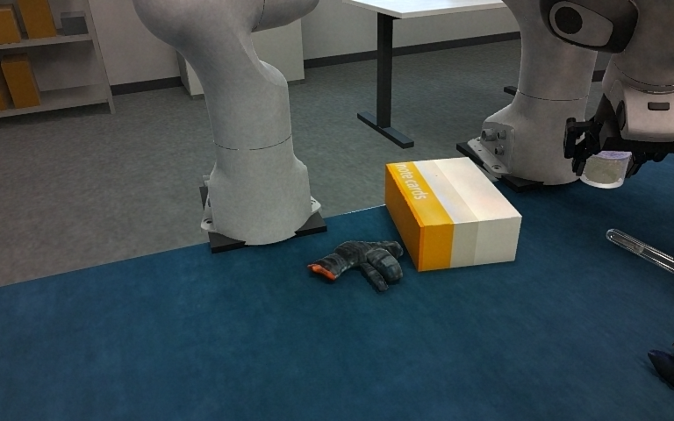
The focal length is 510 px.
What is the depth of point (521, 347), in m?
0.55
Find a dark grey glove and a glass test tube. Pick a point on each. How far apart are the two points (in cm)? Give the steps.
Dark grey glove: at (369, 254), depth ≈ 67.0 cm
Glass test tube: at (659, 256), depth ≈ 65.7 cm
Offset across the image ≈ 37.3 cm
Depth offset = 67.0 − 65.7 = 1.3 cm
Straight-line distance = √(offset across the image² + depth offset²) = √(37.3² + 1.3²) = 37.3 cm
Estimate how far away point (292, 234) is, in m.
0.75
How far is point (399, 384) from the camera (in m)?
0.51
